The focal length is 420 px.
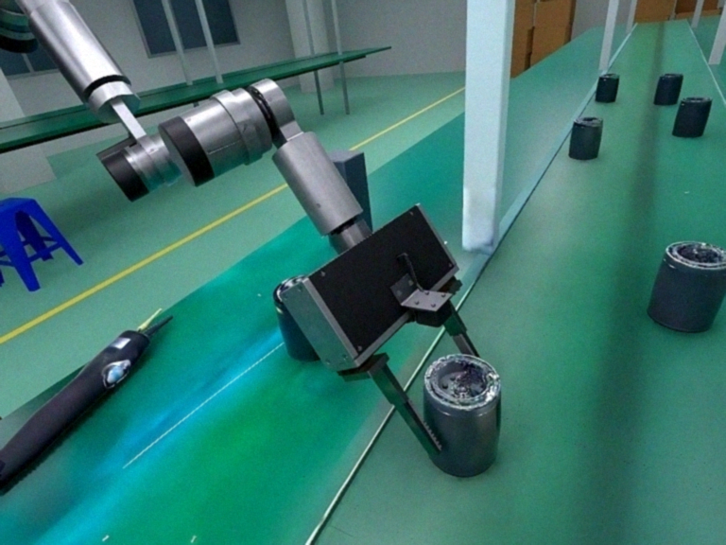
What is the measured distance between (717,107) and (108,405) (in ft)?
5.904

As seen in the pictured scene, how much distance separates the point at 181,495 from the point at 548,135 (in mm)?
1290

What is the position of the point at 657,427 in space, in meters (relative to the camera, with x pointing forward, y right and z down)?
(0.407, 0.287, 0.150)

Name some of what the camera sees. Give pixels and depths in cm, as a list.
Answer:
- black handheld screwdriver (24, 453): 43.1 cm
- black cylinder (610, 80): 151.1 cm
- dark grey cylinder (471, 392): 36.1 cm

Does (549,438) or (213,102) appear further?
(549,438)

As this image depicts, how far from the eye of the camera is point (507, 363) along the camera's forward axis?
501 mm

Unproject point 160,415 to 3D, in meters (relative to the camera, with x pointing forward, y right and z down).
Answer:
(0.484, -0.235, 0.166)

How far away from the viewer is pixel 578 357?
0.497 meters

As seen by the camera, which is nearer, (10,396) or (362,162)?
(362,162)

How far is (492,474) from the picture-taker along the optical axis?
15.19 inches

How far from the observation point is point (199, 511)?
1.247 feet

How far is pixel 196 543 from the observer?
356mm

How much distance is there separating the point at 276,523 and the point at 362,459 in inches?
3.70

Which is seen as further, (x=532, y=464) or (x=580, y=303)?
(x=580, y=303)

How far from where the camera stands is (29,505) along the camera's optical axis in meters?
0.405

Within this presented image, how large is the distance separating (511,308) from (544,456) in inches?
9.15

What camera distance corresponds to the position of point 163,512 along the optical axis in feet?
1.258

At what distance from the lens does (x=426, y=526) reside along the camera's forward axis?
13.93 inches
